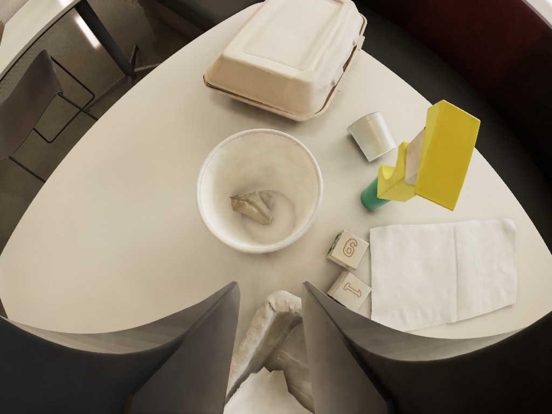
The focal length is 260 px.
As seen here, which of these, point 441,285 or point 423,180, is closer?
point 423,180

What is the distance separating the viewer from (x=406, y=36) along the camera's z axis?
25.87 inches

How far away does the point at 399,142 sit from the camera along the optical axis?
11.92 inches

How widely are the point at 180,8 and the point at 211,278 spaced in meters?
1.054

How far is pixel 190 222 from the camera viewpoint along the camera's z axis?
0.289m

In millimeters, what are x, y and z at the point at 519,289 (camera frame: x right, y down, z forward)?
(357, 120, 250)

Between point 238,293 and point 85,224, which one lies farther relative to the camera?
point 85,224

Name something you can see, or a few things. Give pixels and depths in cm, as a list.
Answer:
- white folded napkin (475,251): 26.4 cm
- small round container (377,133): 26.2 cm
- takeout clamshell box (316,55): 24.3 cm
- crumpled paper (263,215): 26.7 cm
- yellow arch block (392,183): 19.0 cm
- number block (346,288): 23.8 cm

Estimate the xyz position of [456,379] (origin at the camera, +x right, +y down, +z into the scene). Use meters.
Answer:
(0.016, 0.015, 0.016)

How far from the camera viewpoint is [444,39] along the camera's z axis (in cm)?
57.4

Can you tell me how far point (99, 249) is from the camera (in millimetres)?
286

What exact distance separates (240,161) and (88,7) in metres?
1.173

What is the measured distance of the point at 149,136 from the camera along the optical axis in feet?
1.042

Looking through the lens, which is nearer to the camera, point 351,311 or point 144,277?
point 351,311

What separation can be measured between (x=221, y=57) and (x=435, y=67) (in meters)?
0.719

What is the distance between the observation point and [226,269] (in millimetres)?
276

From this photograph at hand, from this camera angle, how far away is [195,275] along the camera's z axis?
276 millimetres

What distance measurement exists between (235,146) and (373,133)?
15.6cm
